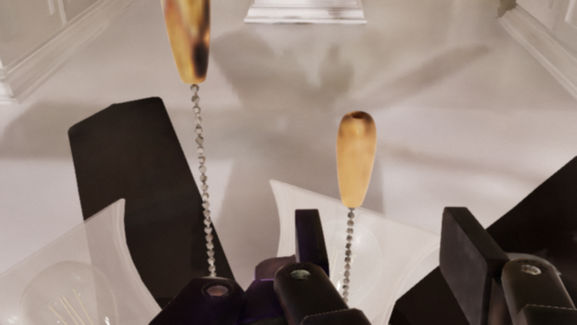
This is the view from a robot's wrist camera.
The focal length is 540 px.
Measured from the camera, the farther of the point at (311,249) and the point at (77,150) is the point at (77,150).
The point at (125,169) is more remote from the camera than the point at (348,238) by 18 inches.
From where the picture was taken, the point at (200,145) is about 8 inches away.
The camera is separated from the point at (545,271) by 5 inches.
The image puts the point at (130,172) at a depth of 27 inches.
